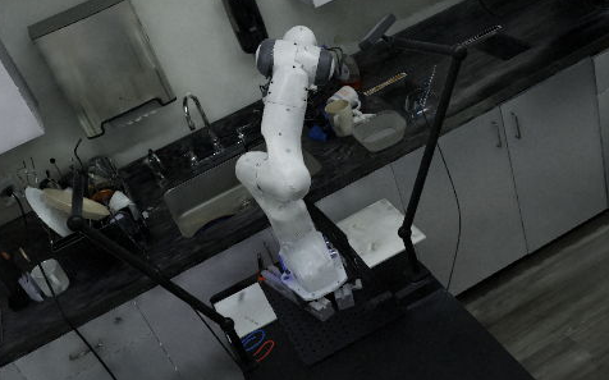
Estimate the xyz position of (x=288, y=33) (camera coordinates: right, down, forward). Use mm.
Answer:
(-45, -445, 2056)

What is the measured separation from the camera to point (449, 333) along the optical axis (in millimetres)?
1825

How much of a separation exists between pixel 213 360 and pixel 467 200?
1.087 meters

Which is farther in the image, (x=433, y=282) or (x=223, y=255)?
(x=223, y=255)

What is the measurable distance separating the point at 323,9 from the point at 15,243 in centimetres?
145.0

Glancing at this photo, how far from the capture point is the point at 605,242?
2.947m

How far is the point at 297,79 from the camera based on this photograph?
6.210 ft

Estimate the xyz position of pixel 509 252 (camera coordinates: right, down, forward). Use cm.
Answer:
(82.4, 25.2, 284.6)

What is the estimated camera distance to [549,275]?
289.8 centimetres

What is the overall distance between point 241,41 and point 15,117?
0.828m

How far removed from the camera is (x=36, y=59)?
2.473 meters

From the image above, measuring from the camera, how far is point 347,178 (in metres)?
2.396

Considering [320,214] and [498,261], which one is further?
[498,261]

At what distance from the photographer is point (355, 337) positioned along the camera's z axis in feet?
6.254

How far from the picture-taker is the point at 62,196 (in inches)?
95.38

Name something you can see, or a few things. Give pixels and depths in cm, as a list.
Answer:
- cabinet door (571, 190): 282.7 cm
- cream mug (335, 109): 260.8 cm
- translucent plastic food tub (384, 131): 252.7 cm

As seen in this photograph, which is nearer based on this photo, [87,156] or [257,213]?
[257,213]

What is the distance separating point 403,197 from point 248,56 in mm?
809
